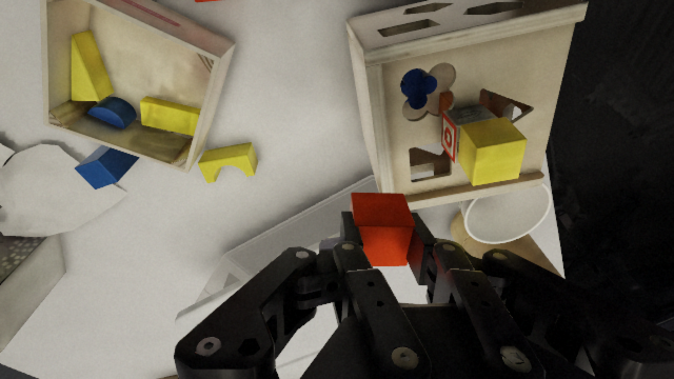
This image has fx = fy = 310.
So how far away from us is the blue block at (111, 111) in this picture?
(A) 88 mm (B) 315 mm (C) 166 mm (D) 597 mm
B
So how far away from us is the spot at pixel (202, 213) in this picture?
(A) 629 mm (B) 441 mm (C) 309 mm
B
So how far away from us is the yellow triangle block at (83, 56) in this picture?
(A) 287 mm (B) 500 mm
A
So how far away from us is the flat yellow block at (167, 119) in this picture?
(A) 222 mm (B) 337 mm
B
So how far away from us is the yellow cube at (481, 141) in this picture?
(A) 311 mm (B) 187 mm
B
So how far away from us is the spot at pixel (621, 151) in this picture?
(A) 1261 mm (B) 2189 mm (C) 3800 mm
A
